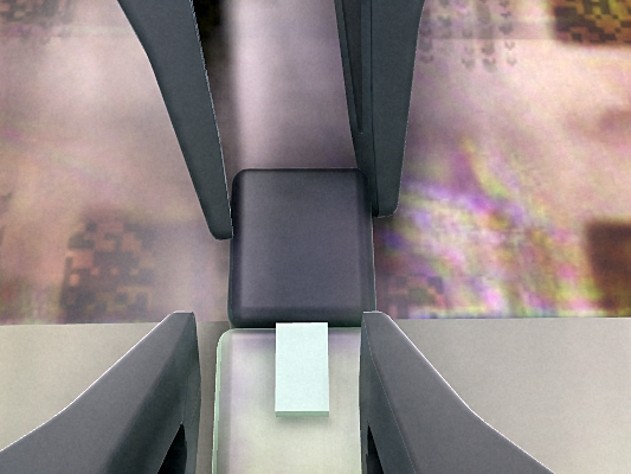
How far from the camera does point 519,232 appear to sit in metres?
0.160

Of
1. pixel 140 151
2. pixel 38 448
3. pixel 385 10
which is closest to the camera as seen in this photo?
pixel 38 448

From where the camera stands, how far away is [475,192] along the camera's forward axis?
16.4cm

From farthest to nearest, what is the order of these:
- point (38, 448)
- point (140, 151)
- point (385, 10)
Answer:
point (140, 151) > point (385, 10) > point (38, 448)

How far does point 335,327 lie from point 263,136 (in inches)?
1.80

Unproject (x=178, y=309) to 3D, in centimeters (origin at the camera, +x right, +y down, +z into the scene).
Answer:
(-2.4, 1.3, 15.2)

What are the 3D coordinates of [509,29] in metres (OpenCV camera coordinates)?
(0.040, -0.043, 0.182)

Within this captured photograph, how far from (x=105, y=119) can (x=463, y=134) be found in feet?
0.228

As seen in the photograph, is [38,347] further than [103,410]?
Yes

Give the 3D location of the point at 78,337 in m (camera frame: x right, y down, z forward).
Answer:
(-0.040, 0.017, 0.147)

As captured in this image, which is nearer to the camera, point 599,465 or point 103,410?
point 103,410

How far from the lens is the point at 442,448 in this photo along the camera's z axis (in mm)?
72

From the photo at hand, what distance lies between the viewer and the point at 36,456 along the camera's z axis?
0.229 ft

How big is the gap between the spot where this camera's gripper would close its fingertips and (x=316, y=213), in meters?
0.039

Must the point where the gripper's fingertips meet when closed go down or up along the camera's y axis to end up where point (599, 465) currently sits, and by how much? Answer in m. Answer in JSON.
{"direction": "down", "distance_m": 0.022}

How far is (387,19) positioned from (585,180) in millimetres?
56

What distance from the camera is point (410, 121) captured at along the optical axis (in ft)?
0.560

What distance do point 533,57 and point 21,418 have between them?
0.119m

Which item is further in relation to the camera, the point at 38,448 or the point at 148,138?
the point at 148,138

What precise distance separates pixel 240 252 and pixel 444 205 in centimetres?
4.1

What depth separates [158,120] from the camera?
0.558 feet

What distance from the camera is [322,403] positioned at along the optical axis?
0.426 ft

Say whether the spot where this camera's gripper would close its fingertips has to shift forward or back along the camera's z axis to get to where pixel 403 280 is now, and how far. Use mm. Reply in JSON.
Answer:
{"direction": "forward", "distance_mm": 40}

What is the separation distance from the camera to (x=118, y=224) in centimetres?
16.0

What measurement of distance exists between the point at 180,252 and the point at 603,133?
0.277 feet

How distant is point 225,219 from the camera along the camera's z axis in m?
0.144

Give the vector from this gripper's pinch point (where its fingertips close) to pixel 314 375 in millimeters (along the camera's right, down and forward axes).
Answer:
(5, 6, 17)
